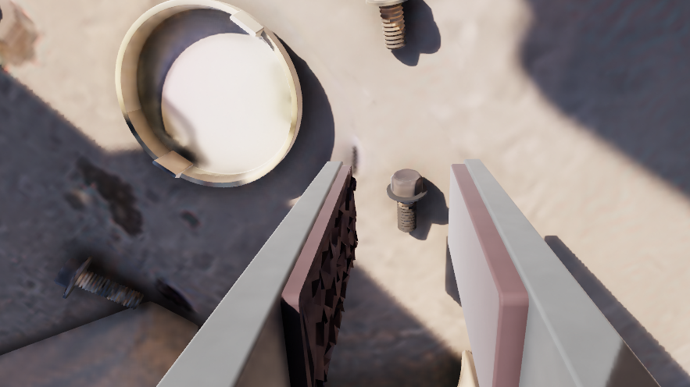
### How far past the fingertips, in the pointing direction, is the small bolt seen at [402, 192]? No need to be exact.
2 centimeters.

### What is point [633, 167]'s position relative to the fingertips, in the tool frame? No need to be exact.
7 centimeters to the right / 0 centimeters up / 3 centimeters forward.

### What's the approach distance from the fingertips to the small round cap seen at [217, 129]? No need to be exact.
3 centimeters.

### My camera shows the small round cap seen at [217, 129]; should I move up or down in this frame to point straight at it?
Up.

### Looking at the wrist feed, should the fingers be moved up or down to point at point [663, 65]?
Up.

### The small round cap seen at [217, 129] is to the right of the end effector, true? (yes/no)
No.

